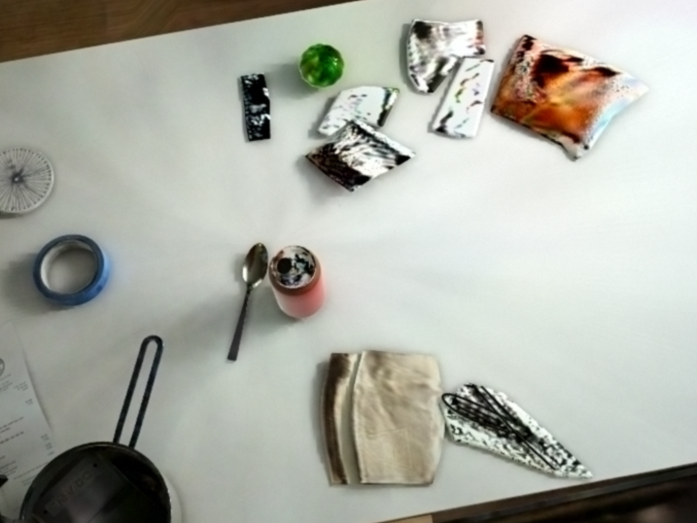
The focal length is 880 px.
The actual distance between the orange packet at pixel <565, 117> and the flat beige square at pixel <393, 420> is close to 0.50 metres.
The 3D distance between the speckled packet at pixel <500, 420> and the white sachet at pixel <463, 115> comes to 0.44 metres.
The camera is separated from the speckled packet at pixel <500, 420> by 1.12 metres.
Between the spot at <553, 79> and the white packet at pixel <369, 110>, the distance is 0.27 metres.
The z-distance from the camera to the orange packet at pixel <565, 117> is 1.25 metres.
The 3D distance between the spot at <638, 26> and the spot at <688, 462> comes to 0.65 metres.
